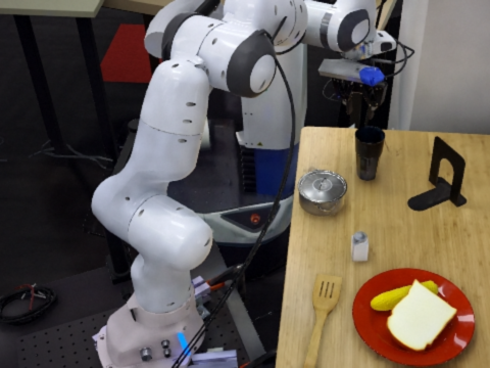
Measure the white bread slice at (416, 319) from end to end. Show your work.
Real size ≈ 13.5 cm
Edges: (398, 344), (436, 295)
Size in pixels = sqrt((436 - 398)^2 + (344 - 295)^2) = 62 px
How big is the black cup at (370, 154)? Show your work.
Real size ≈ 14.4 cm
Edges: (370, 125), (370, 180)
Size in pixels = 180 - 125 = 55 px
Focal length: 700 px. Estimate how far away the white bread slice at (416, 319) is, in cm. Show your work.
Depth = focal length * real size / size in pixels = 700 * 13.5 / 62 = 152.4 cm
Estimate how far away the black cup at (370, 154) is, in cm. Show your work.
Depth = focal length * real size / size in pixels = 700 * 14.4 / 55 = 183.3 cm
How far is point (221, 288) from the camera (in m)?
1.661
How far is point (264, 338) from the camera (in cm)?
244.0
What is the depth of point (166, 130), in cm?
115.0
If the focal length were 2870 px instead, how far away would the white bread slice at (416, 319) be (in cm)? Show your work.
Depth = focal length * real size / size in pixels = 2870 * 13.5 / 62 = 624.9 cm
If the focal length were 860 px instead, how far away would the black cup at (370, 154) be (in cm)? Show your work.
Depth = focal length * real size / size in pixels = 860 * 14.4 / 55 = 225.2 cm
